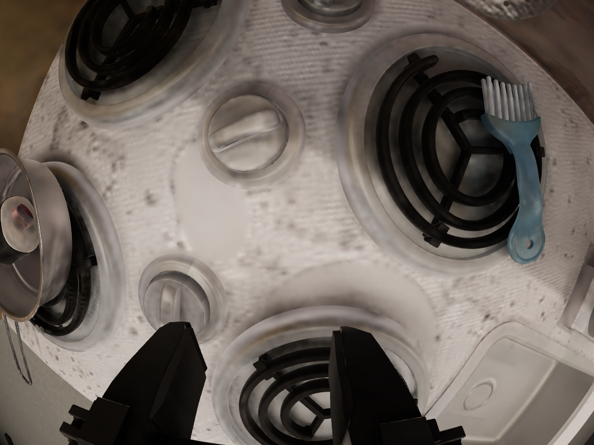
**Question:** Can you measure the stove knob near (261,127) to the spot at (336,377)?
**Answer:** 9.7 centimeters.

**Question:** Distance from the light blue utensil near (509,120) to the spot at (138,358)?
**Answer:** 17.7 centimeters.

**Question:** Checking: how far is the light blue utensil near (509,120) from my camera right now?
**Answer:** 10.4 centimeters.

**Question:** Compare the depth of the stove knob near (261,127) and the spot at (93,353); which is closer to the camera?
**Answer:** The stove knob near (261,127).

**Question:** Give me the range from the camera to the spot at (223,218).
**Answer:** 13.5 centimeters.

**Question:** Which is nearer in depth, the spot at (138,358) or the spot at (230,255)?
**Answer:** The spot at (138,358).

